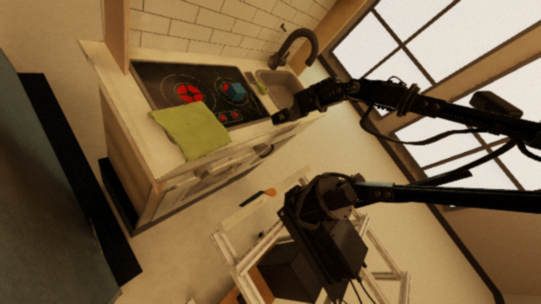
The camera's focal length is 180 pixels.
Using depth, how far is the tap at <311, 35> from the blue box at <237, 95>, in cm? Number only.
31.6

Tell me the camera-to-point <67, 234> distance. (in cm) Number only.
38.7

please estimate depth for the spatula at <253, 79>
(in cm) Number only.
54.3

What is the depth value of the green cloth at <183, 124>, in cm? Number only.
32.3

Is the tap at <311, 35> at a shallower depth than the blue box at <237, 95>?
no

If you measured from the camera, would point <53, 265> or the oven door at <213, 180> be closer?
point <53, 265>

